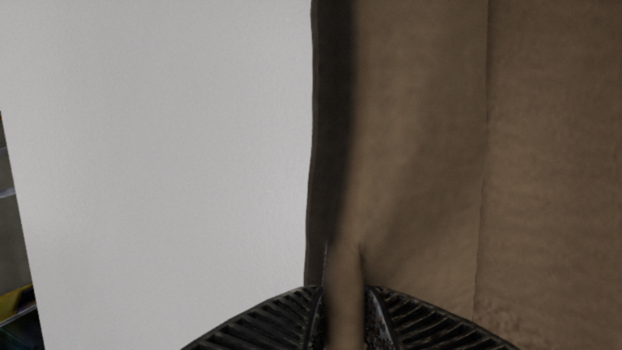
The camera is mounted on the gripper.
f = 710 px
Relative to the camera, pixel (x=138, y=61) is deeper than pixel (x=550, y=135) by 0.137 metres.
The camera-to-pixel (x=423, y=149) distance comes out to 0.173 metres.
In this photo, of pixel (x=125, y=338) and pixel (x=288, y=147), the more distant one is pixel (x=125, y=338).
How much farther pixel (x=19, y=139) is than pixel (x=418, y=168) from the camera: 0.283 metres.
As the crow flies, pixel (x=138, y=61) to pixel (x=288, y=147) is 0.102 metres.
